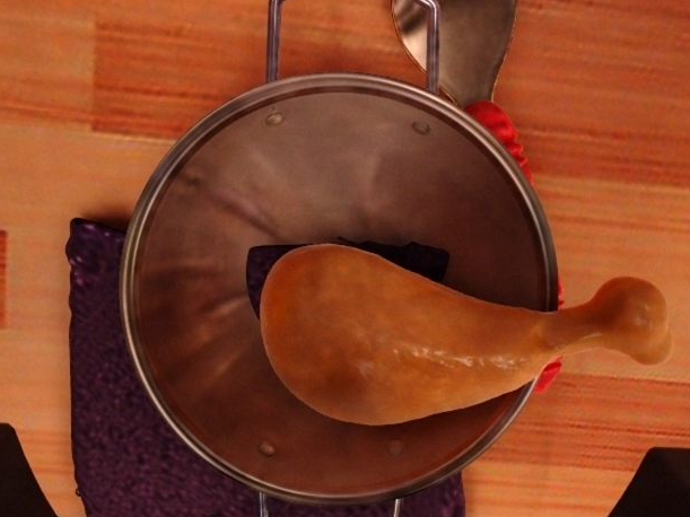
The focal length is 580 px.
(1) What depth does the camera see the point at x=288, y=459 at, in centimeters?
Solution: 14.7 cm
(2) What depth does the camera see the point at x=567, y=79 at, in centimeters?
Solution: 16.7 cm
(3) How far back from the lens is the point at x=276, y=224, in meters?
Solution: 0.161 m
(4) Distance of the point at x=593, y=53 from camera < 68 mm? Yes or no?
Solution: no
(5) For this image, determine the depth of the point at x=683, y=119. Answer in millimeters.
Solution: 170 mm
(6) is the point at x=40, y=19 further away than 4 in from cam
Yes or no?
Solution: yes
